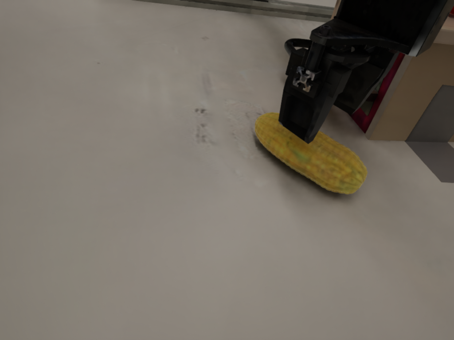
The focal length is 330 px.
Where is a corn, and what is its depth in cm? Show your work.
Pixel: (323, 169)
Edge pixels: (256, 118), (362, 184)
Size in the image = √((362 − 256)² + (184 − 118)²) = 125 px
Actual size ≈ 9.0 cm
Distance from the camera = focal length × actual size ÷ size in the image = 330 × 9.0 ÷ 125 = 23.8 cm
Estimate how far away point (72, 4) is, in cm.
43.3
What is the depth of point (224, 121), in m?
0.289
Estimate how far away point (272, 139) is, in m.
0.246
